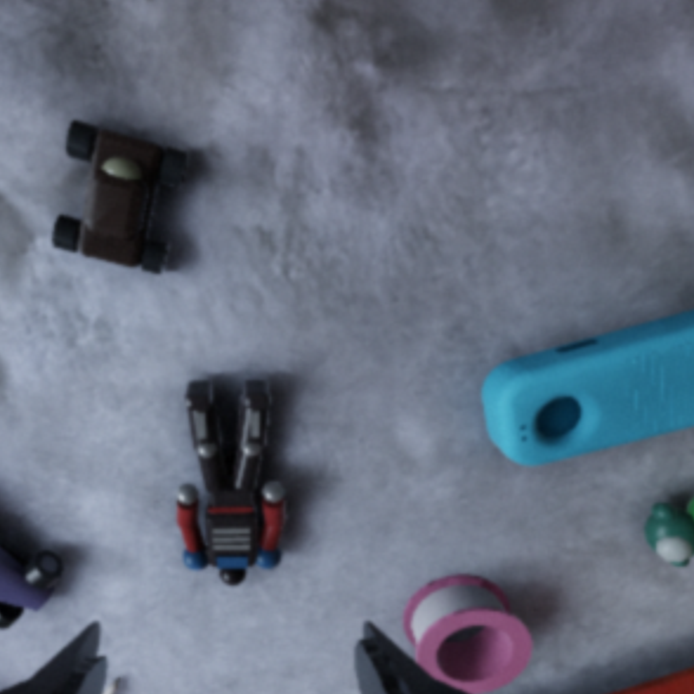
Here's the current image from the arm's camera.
From the lens, the tiny dark toy buggy at pixel (121, 230) is about 0.13 meters away.
Out of the spot at pixel (607, 442) and the spot at pixel (466, 655), the one further from the camera is the spot at pixel (466, 655).
The z-distance from the camera to the spot at pixel (546, 449) is 0.18 meters.
